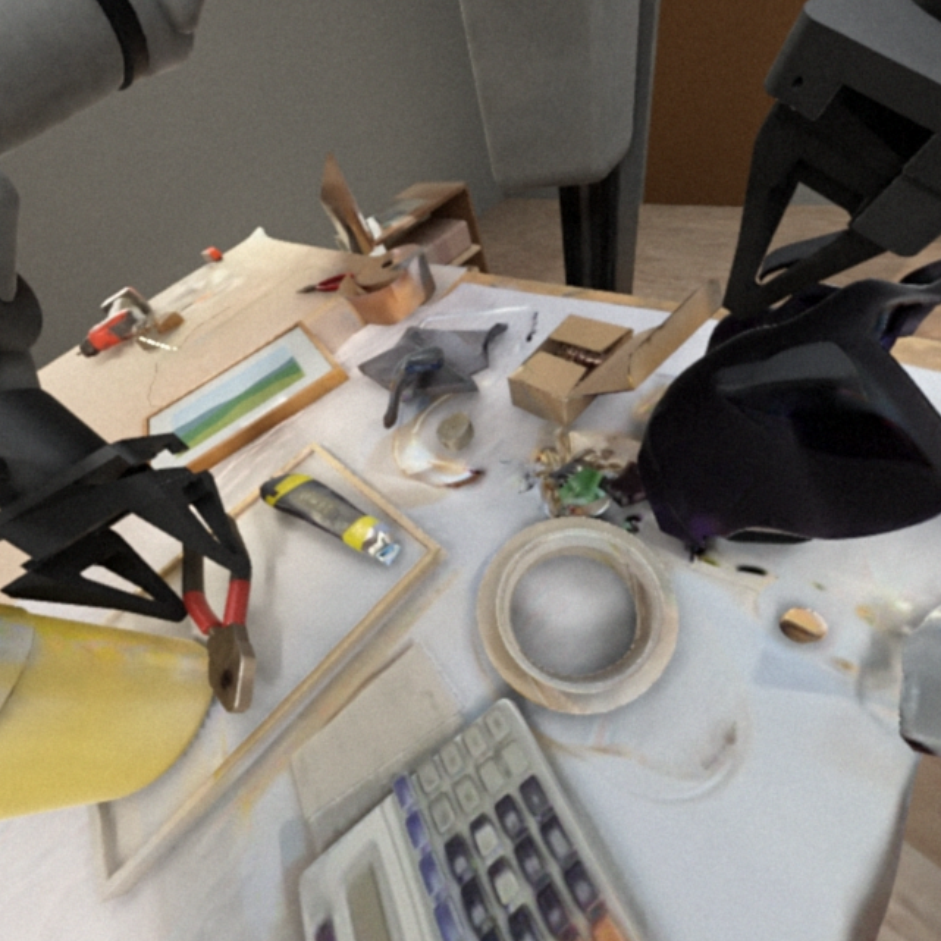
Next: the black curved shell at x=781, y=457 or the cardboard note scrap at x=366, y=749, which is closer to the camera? the black curved shell
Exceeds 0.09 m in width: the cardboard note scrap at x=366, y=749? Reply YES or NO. NO
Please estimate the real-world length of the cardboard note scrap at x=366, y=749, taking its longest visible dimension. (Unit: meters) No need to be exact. 0.10 m
